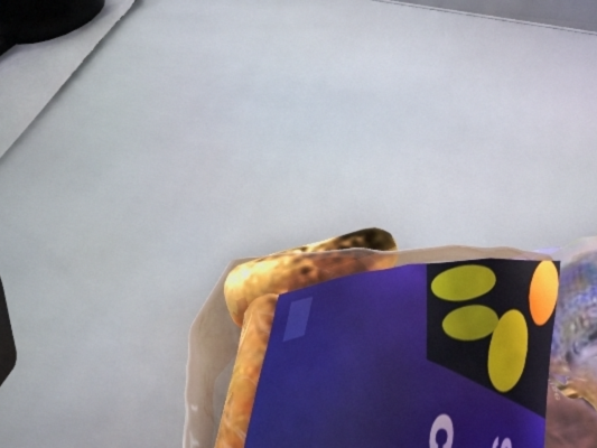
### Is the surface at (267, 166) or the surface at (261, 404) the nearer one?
The surface at (261, 404)

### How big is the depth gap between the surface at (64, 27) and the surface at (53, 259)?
About 2.7 inches

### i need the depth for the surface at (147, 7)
About 10.3 inches

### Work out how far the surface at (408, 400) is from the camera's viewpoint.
About 3.6 inches

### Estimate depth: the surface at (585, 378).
About 5.2 inches

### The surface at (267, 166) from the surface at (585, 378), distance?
About 4.2 inches

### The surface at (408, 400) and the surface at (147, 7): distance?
About 8.6 inches

